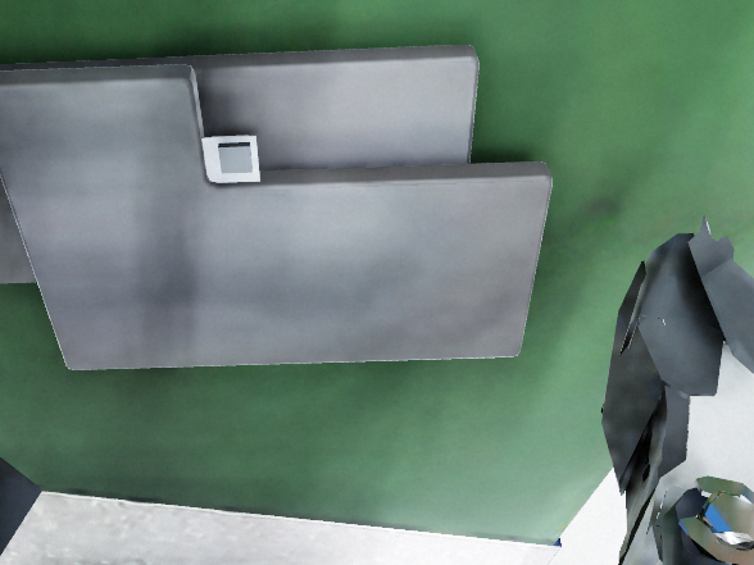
Tell me the distance from the viewpoint to the spot at (x=99, y=9). The spot at (x=99, y=9) sits about 11.9 centimetres away.
The gripper needs to line up with the spot at (x=99, y=9); what side-to-side move does that take? Something like 2.8 centimetres to the left.
Determine the axial distance between the fingertips and the spot at (x=300, y=418). Around 1.5 centimetres to go.
